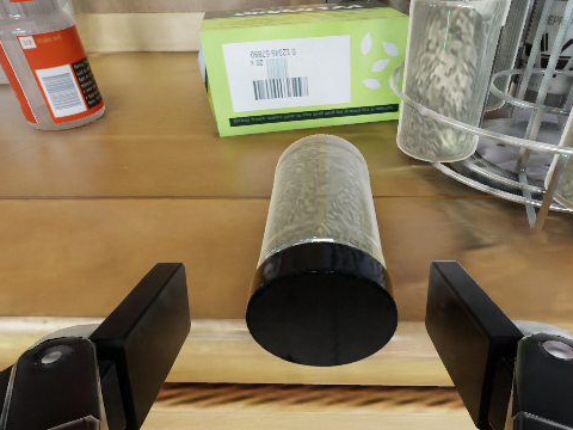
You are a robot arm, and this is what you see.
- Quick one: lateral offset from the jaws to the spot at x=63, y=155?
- 6.3 inches to the left.
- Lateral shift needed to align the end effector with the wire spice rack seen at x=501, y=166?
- 4.2 inches to the right.
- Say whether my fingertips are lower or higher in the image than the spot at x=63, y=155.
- Lower.
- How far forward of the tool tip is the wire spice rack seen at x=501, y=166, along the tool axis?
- About 4.2 inches.
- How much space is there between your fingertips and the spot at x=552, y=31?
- About 8.7 inches.
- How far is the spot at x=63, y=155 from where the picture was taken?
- About 9.9 inches.
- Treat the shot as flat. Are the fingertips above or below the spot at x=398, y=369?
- Above.
